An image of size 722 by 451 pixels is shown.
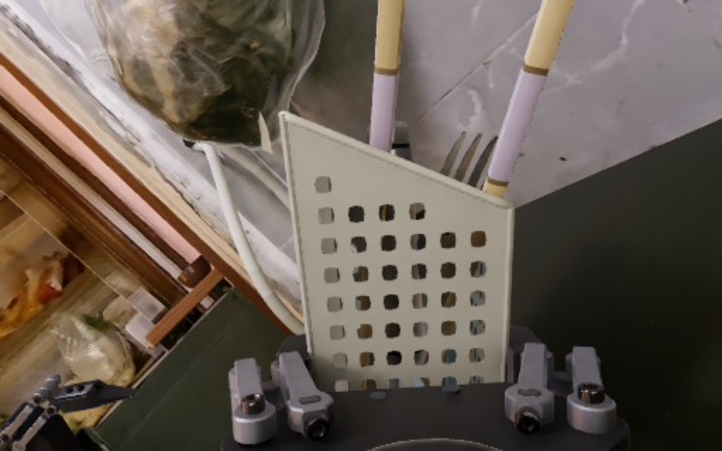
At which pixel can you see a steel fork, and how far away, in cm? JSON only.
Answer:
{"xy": [478, 167], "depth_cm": 18.0}

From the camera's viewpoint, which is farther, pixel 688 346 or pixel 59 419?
pixel 59 419

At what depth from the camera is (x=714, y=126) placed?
35.2 cm

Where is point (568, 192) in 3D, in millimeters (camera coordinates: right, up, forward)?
(189, 30, 463)

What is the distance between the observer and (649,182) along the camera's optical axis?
0.36 m

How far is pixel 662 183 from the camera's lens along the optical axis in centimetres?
34.7

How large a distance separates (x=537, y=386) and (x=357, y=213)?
10.9 centimetres

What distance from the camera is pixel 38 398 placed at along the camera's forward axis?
0.39m

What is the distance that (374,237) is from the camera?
17.0cm

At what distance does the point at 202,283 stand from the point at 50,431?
782 mm

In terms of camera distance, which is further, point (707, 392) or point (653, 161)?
point (653, 161)

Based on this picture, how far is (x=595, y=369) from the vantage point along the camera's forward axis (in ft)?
0.43

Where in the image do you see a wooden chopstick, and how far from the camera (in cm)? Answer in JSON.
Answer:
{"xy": [521, 119], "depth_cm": 14.9}

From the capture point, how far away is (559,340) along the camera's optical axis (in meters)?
0.30

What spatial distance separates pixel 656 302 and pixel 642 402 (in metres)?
0.06

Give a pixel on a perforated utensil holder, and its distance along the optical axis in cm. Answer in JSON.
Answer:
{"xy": [358, 172], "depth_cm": 16.6}

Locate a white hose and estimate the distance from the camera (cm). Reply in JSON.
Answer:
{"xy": [229, 205], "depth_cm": 68.8}

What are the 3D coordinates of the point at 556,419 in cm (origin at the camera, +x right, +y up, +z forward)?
(4.5, -4.5, 11.8)

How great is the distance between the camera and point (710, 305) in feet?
0.76

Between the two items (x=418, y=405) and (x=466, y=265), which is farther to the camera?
(x=466, y=265)

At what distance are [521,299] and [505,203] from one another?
0.759 feet
